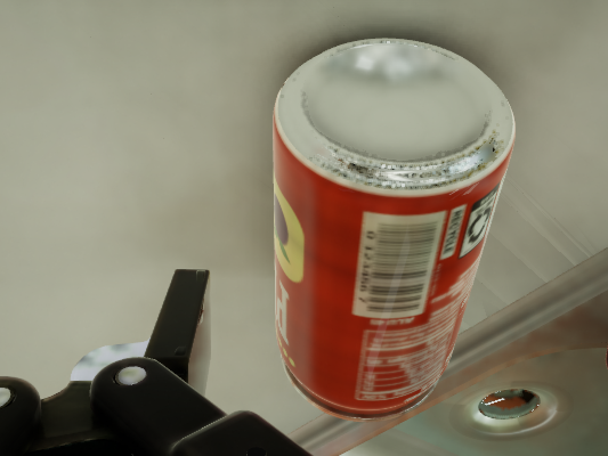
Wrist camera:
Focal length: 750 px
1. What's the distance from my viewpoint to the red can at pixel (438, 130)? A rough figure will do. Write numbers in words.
Eighteen centimetres.
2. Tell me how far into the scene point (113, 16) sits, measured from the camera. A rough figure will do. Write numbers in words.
Nineteen centimetres.
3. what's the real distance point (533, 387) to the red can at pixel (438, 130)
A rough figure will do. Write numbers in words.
Forty-one centimetres.
